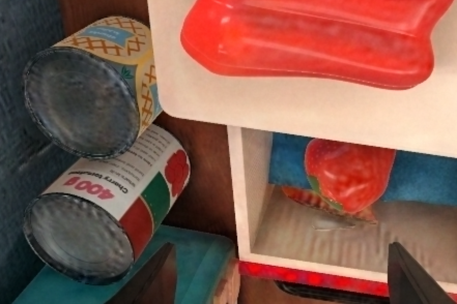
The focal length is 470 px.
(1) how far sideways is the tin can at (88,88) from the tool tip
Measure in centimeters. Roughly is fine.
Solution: left: 10 cm
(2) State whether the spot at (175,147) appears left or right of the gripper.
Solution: left
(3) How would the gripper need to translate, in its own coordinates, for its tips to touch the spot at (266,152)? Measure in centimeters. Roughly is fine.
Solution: left: 1 cm, up: 0 cm, forward: 12 cm
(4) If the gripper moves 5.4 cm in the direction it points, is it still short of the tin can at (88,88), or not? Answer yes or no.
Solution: yes
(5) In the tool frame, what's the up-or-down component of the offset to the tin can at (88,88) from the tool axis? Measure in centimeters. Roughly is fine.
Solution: up: 3 cm
